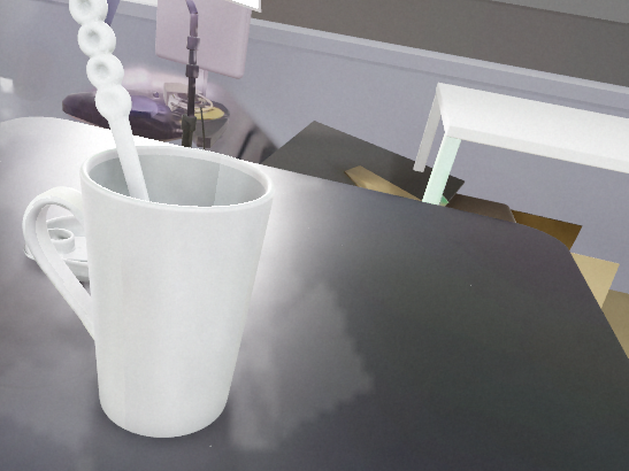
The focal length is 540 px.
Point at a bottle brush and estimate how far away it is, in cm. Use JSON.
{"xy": [119, 102], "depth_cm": 23.3}
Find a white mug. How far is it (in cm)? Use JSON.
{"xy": [190, 275], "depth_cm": 22.2}
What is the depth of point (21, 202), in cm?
48.8
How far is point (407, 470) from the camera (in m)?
0.280
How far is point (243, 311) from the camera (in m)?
0.258
